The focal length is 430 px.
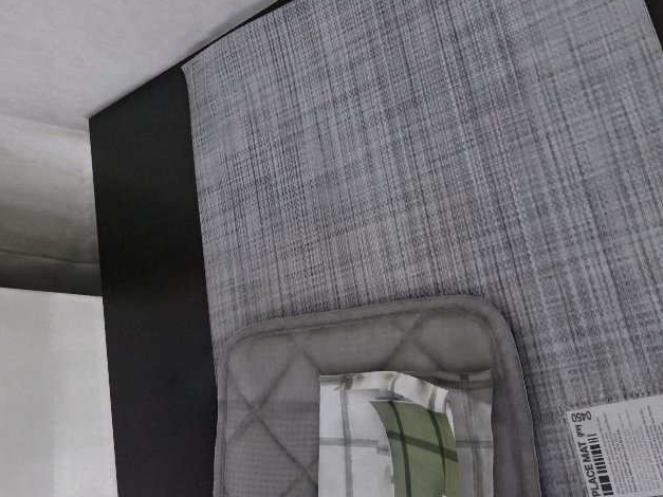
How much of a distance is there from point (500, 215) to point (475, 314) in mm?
60

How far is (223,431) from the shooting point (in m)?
0.31

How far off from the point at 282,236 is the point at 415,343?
0.13 metres

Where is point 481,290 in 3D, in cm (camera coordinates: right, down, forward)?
(8.8, 2.4, 22.9)

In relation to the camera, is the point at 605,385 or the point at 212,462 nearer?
the point at 605,385

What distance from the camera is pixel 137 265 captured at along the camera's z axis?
1.329 ft

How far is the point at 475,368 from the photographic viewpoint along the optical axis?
0.21 meters

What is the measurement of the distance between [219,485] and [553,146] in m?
0.30

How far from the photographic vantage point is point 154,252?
1.301 feet

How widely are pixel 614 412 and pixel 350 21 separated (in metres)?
0.31

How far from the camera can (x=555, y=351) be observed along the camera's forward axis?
198 mm

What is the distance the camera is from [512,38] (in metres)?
0.25

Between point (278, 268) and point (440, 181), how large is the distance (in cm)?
13.0

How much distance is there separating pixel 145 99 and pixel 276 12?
151mm

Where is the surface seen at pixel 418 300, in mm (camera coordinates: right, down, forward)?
(53, 31, 241)

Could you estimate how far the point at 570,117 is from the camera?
0.718ft

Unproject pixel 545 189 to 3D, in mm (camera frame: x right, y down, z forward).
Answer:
(121, -33, 219)

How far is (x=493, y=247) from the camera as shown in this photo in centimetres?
23.0

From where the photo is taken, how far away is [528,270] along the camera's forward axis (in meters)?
0.22
